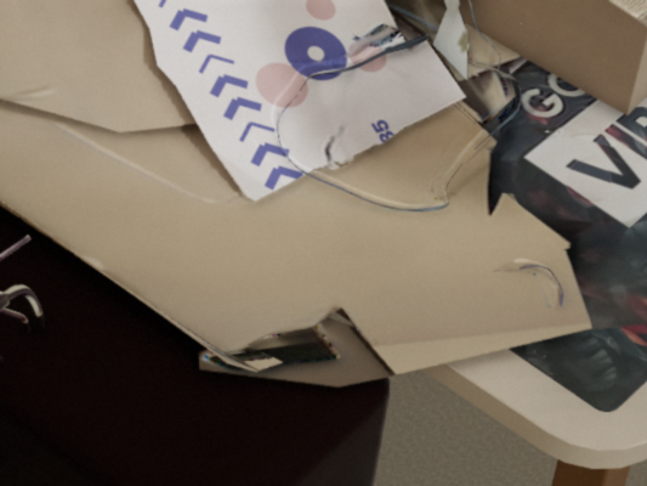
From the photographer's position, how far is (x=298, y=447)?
2391 millimetres

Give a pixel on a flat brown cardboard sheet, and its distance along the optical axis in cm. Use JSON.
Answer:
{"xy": [446, 289], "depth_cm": 249.6}

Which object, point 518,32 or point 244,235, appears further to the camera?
point 518,32

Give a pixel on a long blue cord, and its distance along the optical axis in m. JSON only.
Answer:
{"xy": [324, 72], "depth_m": 2.622}

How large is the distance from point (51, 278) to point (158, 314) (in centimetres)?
9.4

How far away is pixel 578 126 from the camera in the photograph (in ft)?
8.701

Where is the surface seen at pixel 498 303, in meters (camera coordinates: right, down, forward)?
(0.145, 0.050, 2.492)

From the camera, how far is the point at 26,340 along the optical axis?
2.433 m

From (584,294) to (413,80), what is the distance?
10.45 inches

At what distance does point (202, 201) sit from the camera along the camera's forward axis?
2.535m

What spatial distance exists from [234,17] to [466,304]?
349 millimetres

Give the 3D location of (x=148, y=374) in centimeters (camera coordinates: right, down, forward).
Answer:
(-14.1, 10.6, 242.1)

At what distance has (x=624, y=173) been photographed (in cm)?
262.0

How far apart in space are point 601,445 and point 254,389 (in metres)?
0.282

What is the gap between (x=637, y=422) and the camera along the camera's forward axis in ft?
7.993

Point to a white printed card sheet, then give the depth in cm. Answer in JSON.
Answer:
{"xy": [239, 92], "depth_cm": 259.1}

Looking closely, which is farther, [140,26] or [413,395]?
[413,395]

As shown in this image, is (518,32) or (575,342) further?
(518,32)

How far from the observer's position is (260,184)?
254.5 centimetres

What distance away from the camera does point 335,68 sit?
263.3 centimetres
